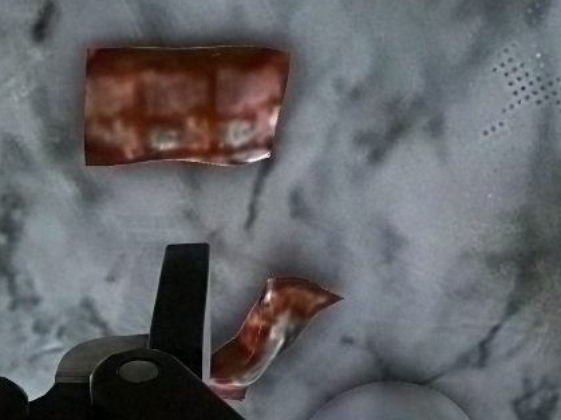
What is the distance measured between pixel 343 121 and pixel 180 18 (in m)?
0.061

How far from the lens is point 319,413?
346mm

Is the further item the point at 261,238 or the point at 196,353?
the point at 261,238

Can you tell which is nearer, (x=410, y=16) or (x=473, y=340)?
(x=410, y=16)

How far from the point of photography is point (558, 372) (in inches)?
13.73

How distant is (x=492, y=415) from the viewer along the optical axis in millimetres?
354

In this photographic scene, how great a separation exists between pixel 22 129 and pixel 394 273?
0.131 metres

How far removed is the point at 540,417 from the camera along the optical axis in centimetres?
35.5

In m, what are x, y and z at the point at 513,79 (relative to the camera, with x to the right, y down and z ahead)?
(0.072, -0.041, 0.308)

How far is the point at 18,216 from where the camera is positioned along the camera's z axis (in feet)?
1.042

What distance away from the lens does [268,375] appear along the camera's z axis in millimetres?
344

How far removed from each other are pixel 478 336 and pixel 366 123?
0.086 metres

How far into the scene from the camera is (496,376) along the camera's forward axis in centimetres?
34.8

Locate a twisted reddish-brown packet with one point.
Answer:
[257, 333]

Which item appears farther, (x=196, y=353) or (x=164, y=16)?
(x=164, y=16)

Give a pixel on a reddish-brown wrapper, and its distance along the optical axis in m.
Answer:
(228, 125), 0.298 m

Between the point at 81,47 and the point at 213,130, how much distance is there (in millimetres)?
48

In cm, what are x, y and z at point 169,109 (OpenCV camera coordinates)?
(-3.4, -3.1, 29.6)

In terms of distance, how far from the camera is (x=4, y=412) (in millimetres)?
109
